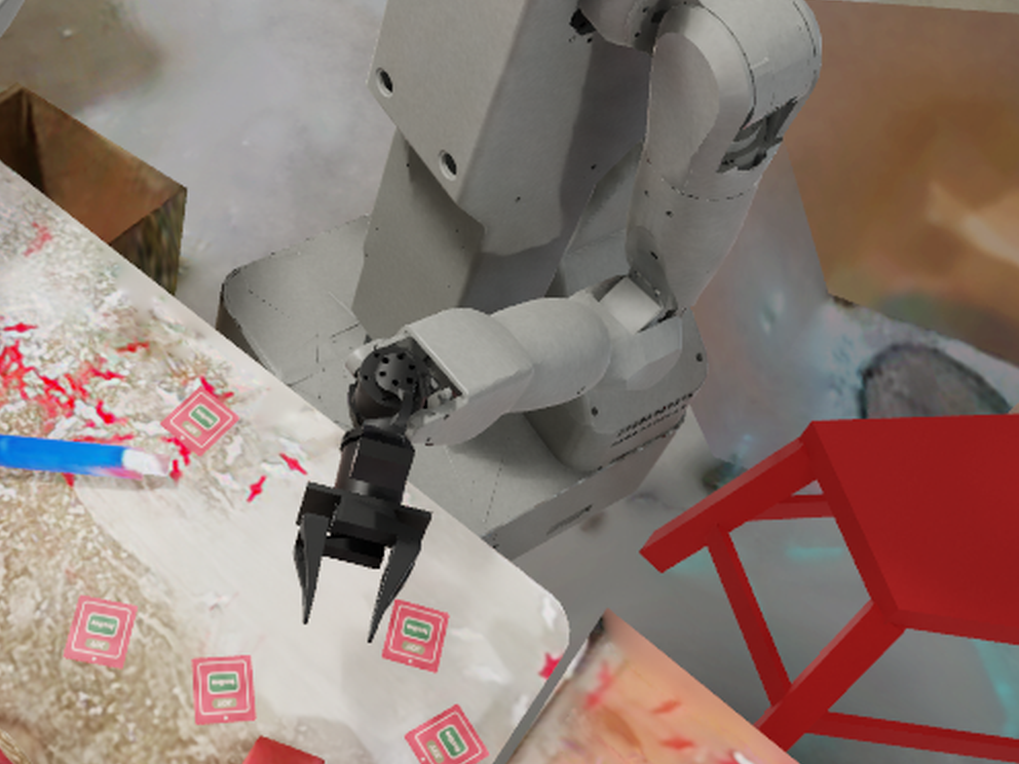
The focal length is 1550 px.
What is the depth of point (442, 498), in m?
2.003
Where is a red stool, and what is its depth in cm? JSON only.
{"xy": [960, 520], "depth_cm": 187.1}
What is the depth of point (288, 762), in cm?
123.2
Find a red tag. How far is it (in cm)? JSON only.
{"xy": [214, 686], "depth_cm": 128.8}
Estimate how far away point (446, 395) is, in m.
1.319
